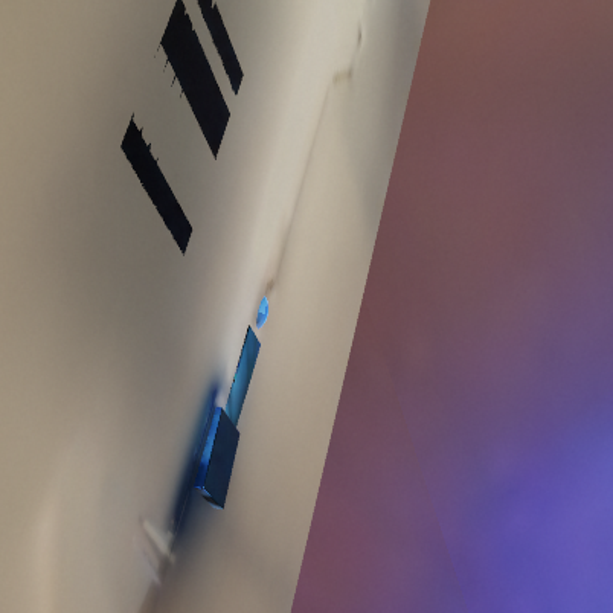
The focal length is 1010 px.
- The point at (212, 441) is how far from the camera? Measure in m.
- 1.75 m
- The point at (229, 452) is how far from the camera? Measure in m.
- 1.82 m
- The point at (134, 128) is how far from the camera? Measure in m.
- 1.38 m
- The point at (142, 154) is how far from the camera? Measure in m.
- 1.41 m
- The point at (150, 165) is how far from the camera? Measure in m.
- 1.44 m
